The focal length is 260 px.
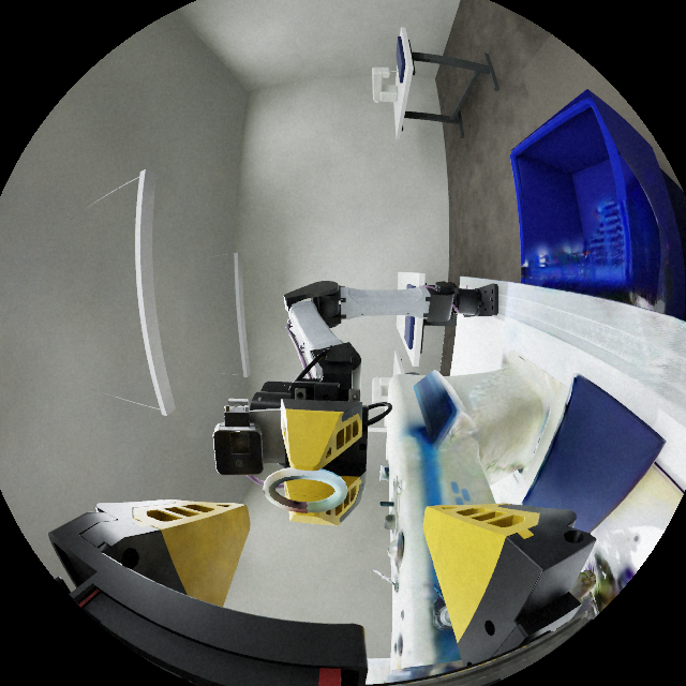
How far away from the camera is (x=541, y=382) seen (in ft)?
1.019

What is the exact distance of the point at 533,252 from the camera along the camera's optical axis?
0.601 meters

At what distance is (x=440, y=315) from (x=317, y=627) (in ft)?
1.902

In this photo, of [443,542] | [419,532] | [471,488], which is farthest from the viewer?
[471,488]

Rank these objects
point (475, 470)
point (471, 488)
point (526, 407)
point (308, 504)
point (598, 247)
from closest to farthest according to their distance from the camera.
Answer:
point (308, 504) < point (471, 488) < point (475, 470) < point (526, 407) < point (598, 247)

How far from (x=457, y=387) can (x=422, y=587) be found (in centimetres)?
32.5

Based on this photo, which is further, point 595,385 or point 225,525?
point 595,385

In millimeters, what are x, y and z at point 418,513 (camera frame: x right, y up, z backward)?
(59, -134, -165)

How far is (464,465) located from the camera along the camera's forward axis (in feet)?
0.699

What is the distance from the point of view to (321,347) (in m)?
0.369

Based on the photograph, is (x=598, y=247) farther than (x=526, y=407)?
Yes

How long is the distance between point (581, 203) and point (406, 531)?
104.3cm

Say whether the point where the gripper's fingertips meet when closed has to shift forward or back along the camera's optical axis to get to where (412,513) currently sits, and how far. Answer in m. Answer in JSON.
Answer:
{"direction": "forward", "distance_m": 0.072}

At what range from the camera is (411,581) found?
114 millimetres

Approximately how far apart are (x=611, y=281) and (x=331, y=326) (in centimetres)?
83.0

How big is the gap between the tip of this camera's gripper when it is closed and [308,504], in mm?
28

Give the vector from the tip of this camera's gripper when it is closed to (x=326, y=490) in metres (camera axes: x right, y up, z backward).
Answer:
(-0.008, -0.015, -0.052)

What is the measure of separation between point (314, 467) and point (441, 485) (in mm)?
139

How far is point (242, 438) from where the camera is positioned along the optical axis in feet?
0.651

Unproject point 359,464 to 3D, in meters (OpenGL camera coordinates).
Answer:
(0.013, -0.099, -0.193)

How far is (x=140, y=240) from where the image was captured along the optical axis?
824mm

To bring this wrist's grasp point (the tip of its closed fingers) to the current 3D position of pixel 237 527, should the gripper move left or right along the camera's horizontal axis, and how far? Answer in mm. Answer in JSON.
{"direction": "left", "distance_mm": 42}

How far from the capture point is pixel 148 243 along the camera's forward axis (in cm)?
87.4

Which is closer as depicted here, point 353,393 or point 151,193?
point 353,393

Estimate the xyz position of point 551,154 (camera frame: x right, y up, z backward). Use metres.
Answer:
(0.665, 0.600, -0.464)

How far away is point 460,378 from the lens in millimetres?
414

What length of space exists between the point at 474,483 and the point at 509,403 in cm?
17.8
